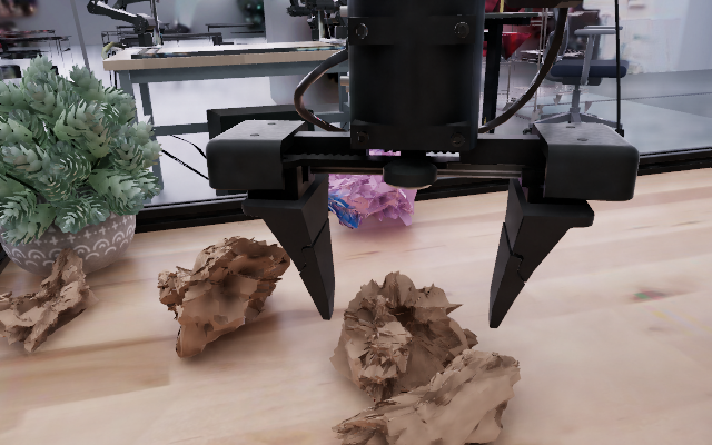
| the point at (333, 228) depth value | 486 mm. |
| the brown crumpled paper ball at (221, 303) vs the green plant at (68, 200) nearer | The brown crumpled paper ball. |
| the point at (308, 174) observed depth | 263 mm. |
| depth order the point at (282, 324) vs the point at (481, 267) - farther | The point at (481, 267). |
| the point at (94, 302) depth estimate | 369 mm. |
